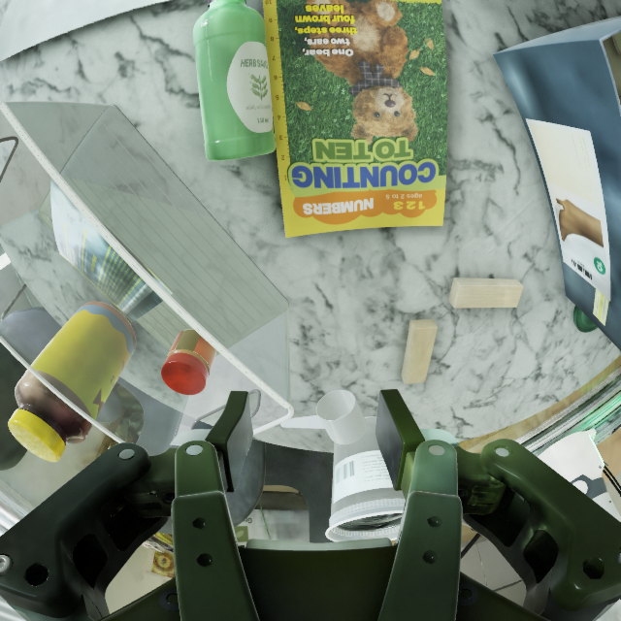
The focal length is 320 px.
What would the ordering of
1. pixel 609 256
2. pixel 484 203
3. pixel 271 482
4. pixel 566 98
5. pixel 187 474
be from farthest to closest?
pixel 271 482, pixel 484 203, pixel 609 256, pixel 566 98, pixel 187 474

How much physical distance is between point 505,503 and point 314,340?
0.251 metres

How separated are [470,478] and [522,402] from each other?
1.402 ft

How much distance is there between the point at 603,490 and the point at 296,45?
74.5 cm

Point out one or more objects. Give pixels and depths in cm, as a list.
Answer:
- wooden block (422, 352): 30.7 cm
- jar (62, 417): 18.9 cm
- plastic scoop (352, 422): 32.7 cm
- green bottle (223, 120): 16.5 cm

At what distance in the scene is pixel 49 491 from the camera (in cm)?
89.9

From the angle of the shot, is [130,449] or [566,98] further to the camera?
[566,98]

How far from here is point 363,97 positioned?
19.2cm

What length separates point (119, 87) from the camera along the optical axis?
0.180 m

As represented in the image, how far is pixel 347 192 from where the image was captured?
229 mm

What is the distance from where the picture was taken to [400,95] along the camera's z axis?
0.622 feet

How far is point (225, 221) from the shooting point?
0.816 feet

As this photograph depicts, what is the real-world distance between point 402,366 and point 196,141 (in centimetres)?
29.6

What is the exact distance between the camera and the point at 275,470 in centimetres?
101.9

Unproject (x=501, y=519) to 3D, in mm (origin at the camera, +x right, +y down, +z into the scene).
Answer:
(57, 62, 69)

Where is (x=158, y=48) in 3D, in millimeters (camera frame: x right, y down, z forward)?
(-115, -199, 166)

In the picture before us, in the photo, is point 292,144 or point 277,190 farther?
point 277,190

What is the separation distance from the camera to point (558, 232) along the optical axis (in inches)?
9.49
